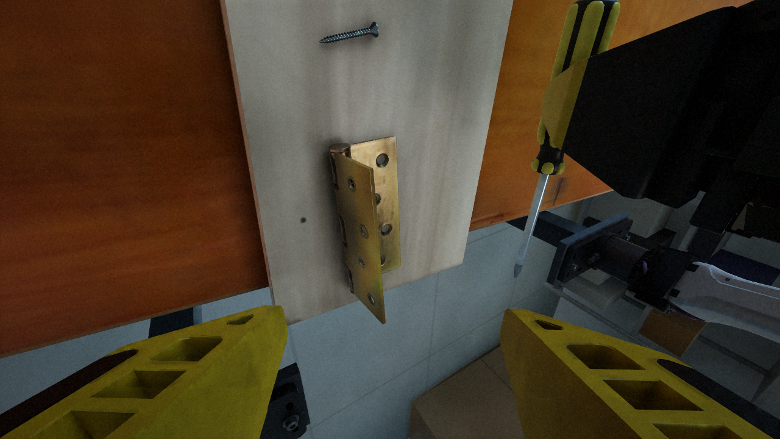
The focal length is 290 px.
1. Advance the TCP 3 cm along its approach direction: would it remain short of the brass door hinge at (364, 261)?
Yes.
2. How far from the tips of my gripper is the loose dark screw at (375, 32)?
The gap is 13.6 cm.
3. Does the point at (102, 244) lie closer than 9 cm to the tips of the claw?
No.
4. To point the jaws dead-on at the point at (769, 1), how much should they move horizontally and vertically in the end effector's frame?
10.1 cm right and 8.7 cm up.
5. Tell me how much farther the gripper must advance to line up with the point at (555, 69).
10.3 cm more.
